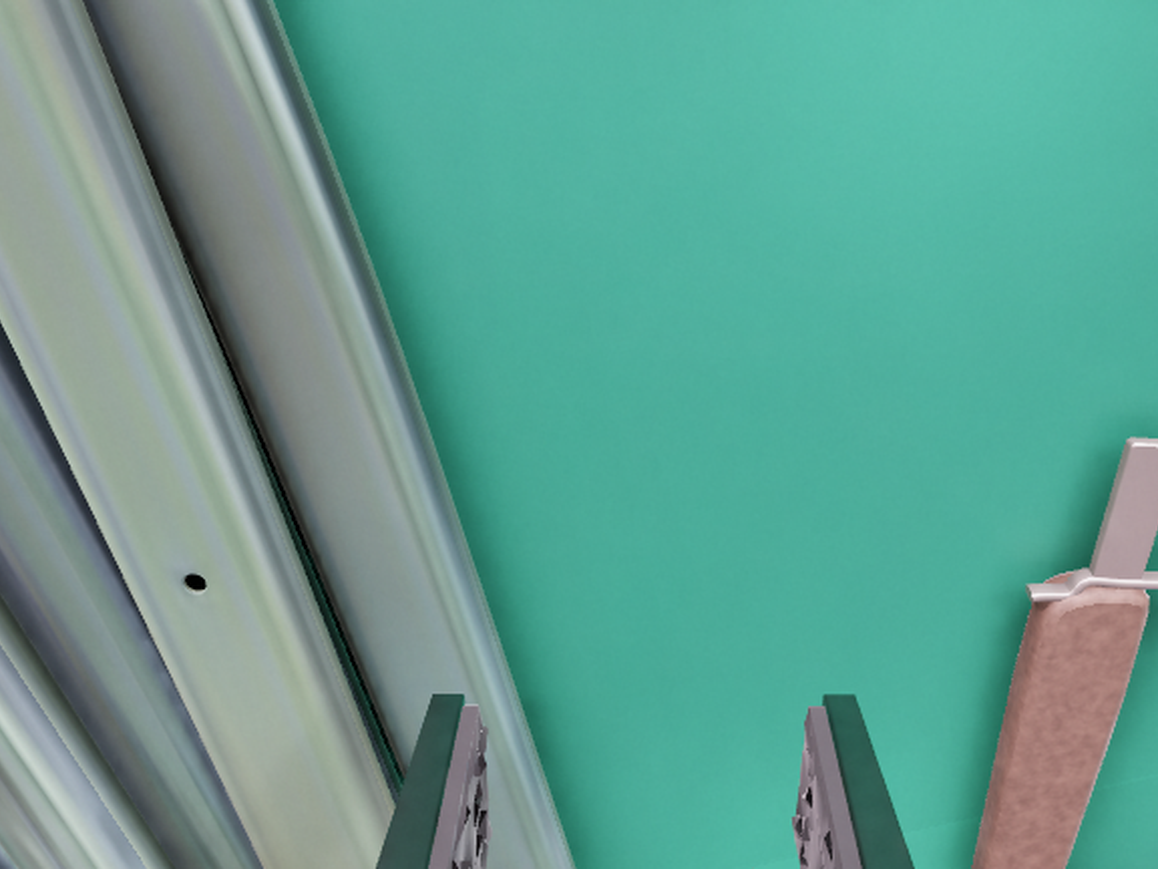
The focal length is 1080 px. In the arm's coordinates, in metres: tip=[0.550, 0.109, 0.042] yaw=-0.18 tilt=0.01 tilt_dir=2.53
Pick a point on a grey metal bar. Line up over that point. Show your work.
Grey metal bar: at (183, 556)
Going straight down, the gripper lands at: (643, 467)
Gap right in the image ≈ -0.078 m
Gap up in the image ≈ 0.001 m
Image right, in the arm's axes = (cos(yaw), sin(yaw)) = (cos(-0.18), sin(-0.18)) = (0.984, -0.179)
Image up, in the arm's axes = (-sin(yaw), cos(yaw)) = (0.179, 0.984)
Move = gap right * image right + gap up * image up = -0.078 * (0.984, -0.179) + 0.001 * (0.179, 0.984) = (-0.077, 0.015) m
New position = tip + move = (0.550, 0.109) + (-0.077, 0.015) = (0.473, 0.124) m
Length of the move = sqrt((-0.077)^2 + 0.015^2) = 0.078 m
Lined up before moving (within 0.02 m)? 0.078 >= 0.02, so no
